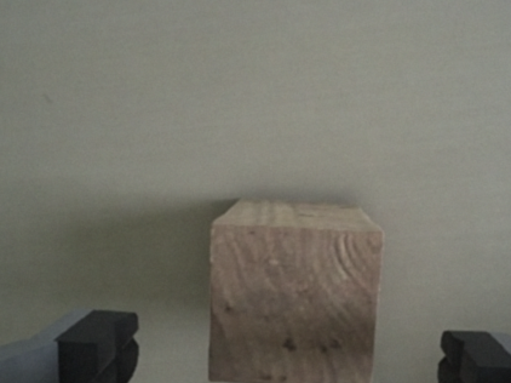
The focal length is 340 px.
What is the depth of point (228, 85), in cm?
14.0
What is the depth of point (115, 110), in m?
0.14
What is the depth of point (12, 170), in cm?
14.6
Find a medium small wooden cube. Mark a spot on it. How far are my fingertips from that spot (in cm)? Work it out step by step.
Where the fingertips would meet: pixel (288, 343), depth ≈ 8.8 cm
Medium small wooden cube: pixel (315, 318), depth ≈ 9.8 cm
Ahead = object depth - fingertip depth = 9.8 - 8.8 = 1.0 cm
Right of the fingertips ≈ 0.8 cm
Down from the fingertips ≈ -0.3 cm
Distance = √(ahead² + right² + down²) = √(1.0² + 0.8² + (-0.3)²) = 1.3 cm
